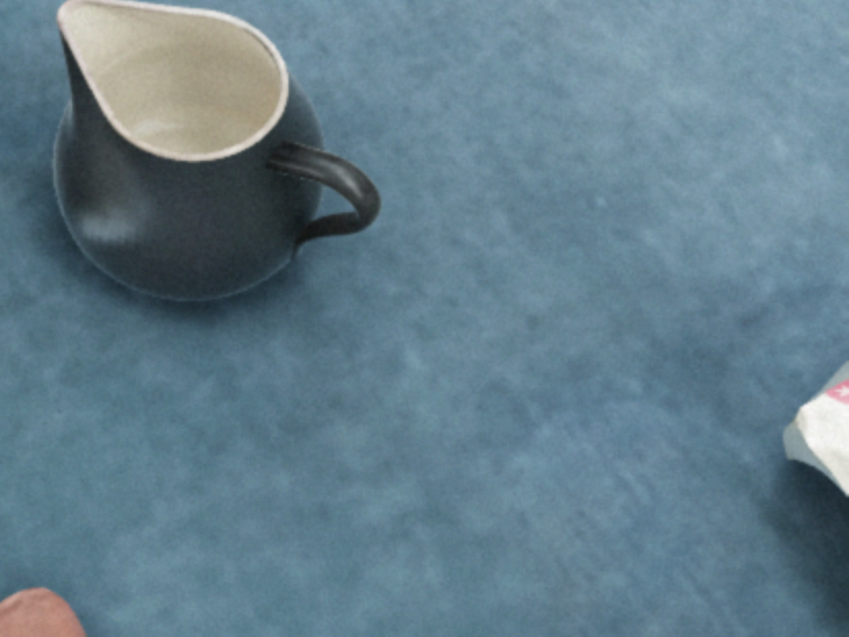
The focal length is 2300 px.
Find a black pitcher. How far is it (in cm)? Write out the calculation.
Position in the image: (211, 116)
Endpoints: (215, 298), (220, 12)
Size in the image = √((220 − 215)² + (298 − 12)²) = 286 px
True size ≈ 9.3 cm
Distance = focal length × true size / size in the image = 2300 × 9.3 / 286 = 74.8 cm
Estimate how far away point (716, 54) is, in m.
0.828
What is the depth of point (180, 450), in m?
0.731
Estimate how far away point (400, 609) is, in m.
0.700
